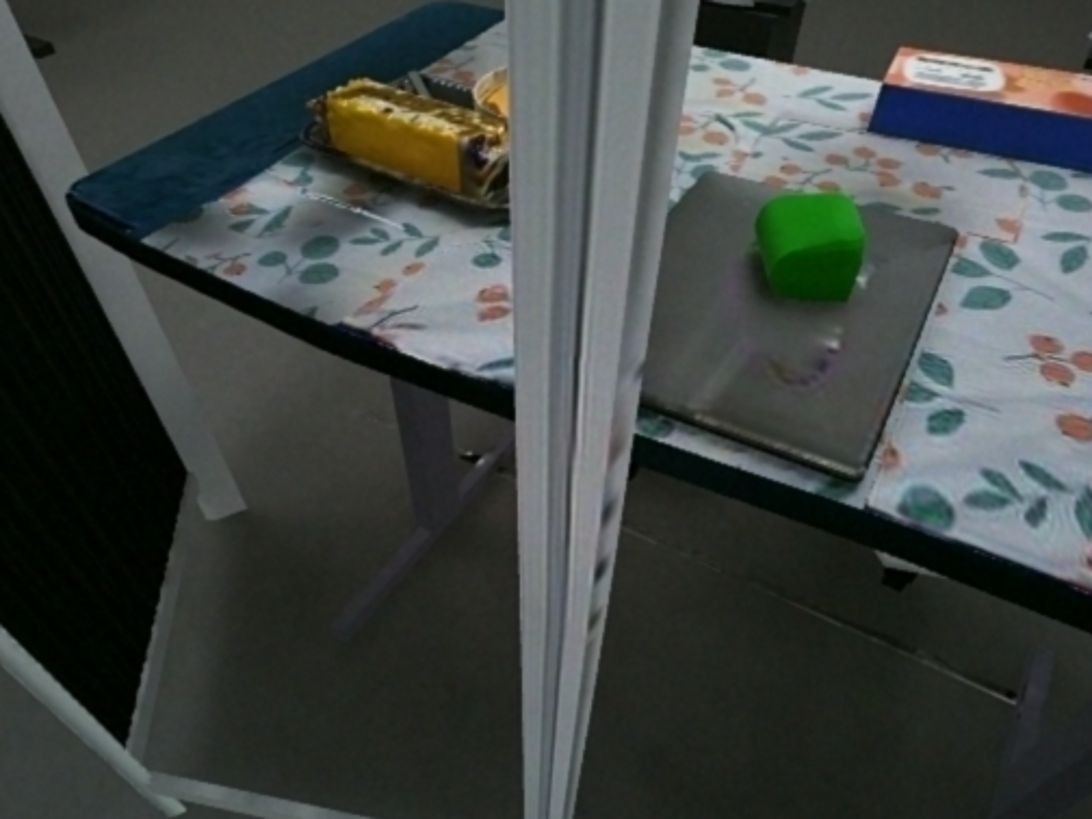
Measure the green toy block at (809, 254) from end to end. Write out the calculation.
True size ≈ 7.8 cm
Endpoints: (809, 192), (809, 300)
Size in the image = 300 − 192 = 108 px
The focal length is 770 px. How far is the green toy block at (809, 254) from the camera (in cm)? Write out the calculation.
Depth = focal length × true size ÷ size in the image = 770 × 7.8 ÷ 108 = 55.6 cm
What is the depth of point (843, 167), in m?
0.706
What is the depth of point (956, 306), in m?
0.568
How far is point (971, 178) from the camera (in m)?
0.688
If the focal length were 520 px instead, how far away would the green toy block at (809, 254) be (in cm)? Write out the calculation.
Depth = focal length × true size ÷ size in the image = 520 × 7.8 ÷ 108 = 37.6 cm
